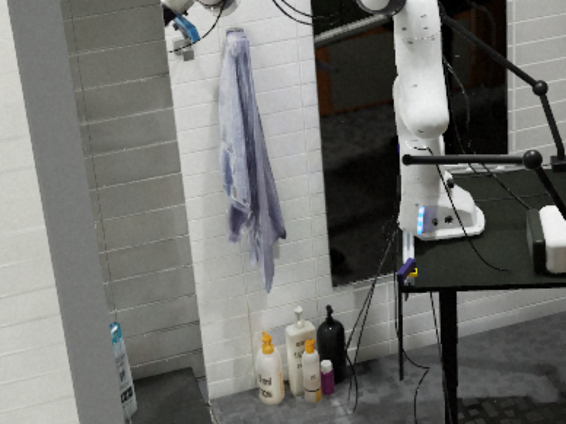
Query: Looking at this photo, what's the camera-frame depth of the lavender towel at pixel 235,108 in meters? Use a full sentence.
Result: Relative to the camera, the lavender towel at pixel 235,108 sits at a depth of 4.11 meters.
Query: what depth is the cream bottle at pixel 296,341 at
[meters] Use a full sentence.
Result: Seen from the camera, the cream bottle at pixel 296,341 lies at a depth of 4.58 meters.
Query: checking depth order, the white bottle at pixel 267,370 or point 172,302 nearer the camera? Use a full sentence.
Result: From the camera's viewpoint, the closer of the white bottle at pixel 267,370 and point 172,302 is point 172,302.
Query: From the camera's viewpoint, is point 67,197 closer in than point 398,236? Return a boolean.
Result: true
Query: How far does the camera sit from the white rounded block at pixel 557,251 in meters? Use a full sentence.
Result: The z-distance from the camera to the white rounded block at pixel 557,251 is 3.43 meters.
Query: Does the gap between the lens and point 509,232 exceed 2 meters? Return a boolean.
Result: true
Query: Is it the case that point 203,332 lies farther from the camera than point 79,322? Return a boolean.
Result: true
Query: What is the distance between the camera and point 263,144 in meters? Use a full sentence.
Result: Measured from the camera, point 263,144 is 4.31 meters away.
